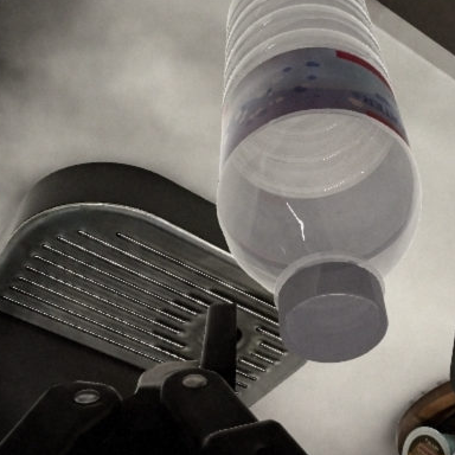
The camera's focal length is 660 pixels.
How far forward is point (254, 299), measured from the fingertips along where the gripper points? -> 207 mm
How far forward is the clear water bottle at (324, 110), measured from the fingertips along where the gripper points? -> 37 mm
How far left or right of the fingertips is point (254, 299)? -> 14 mm to the left
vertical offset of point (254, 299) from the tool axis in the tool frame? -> 77 mm down
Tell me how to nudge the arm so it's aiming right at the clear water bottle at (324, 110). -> 1 mm to the left, then 52 mm up
